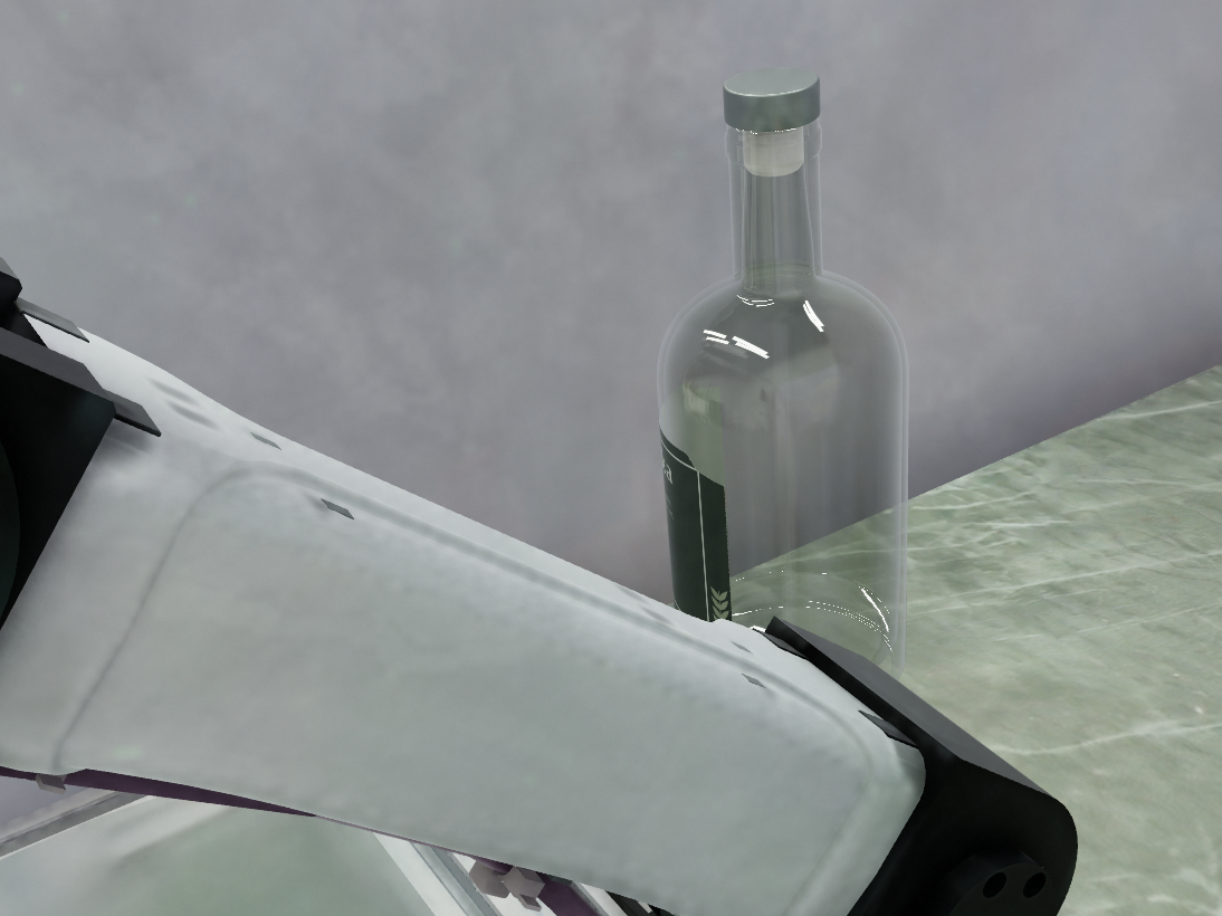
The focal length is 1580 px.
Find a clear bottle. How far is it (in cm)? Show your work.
Pixel: (770, 437)
Endpoints: (657, 398), (909, 398)
Apparent span = 909 − 657 = 252 px
Physical span ≈ 8.8 cm
Depth = focal length × physical span ÷ apparent span = 1580 × 8.8 ÷ 252 = 55.2 cm
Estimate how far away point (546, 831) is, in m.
0.288
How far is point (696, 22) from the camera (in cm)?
60.7
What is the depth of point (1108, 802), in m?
0.552
